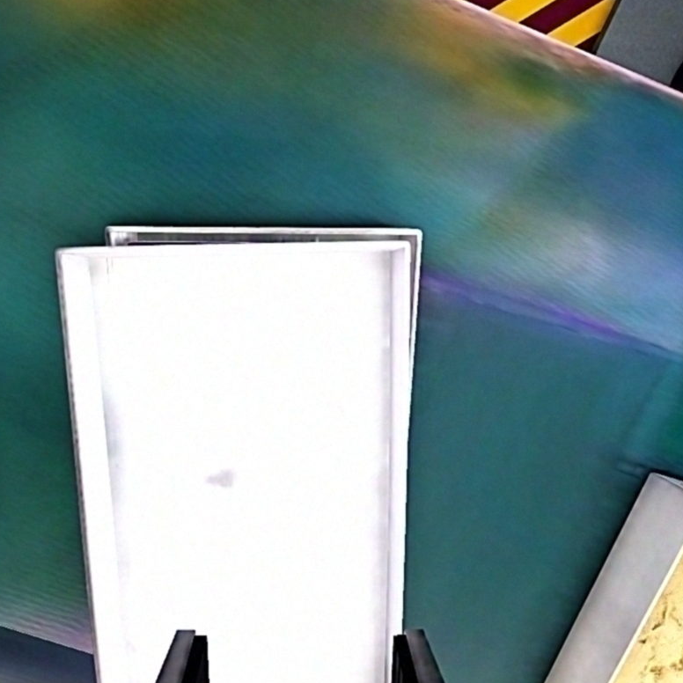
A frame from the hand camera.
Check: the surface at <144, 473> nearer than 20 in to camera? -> Yes
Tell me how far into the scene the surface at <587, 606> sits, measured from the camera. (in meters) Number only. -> 0.26
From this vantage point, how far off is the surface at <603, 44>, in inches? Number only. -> 34
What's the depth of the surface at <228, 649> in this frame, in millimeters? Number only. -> 209
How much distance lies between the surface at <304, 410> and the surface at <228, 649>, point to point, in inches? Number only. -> 4
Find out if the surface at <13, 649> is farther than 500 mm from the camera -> No
